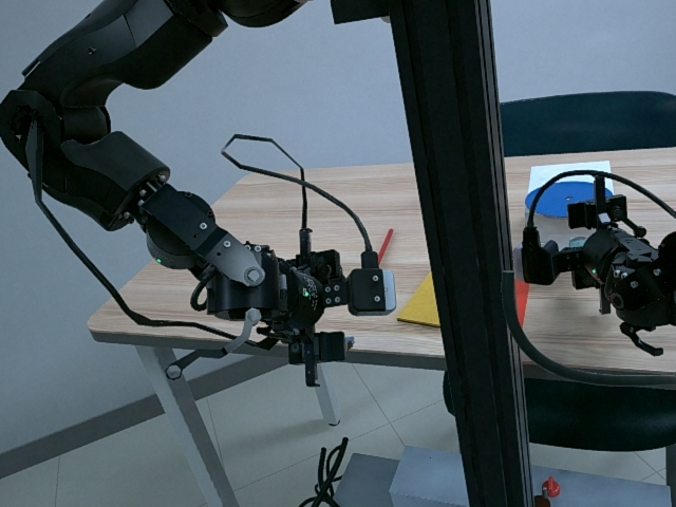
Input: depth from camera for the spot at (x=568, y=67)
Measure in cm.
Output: 189
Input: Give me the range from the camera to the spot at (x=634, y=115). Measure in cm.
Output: 114
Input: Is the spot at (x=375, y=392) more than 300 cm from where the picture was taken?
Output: No
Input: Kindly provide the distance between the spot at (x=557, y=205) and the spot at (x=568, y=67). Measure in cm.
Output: 128
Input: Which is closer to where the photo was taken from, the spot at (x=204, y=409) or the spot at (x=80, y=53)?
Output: spot at (x=80, y=53)
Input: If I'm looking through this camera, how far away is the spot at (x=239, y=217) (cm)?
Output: 120
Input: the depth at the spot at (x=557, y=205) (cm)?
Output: 80
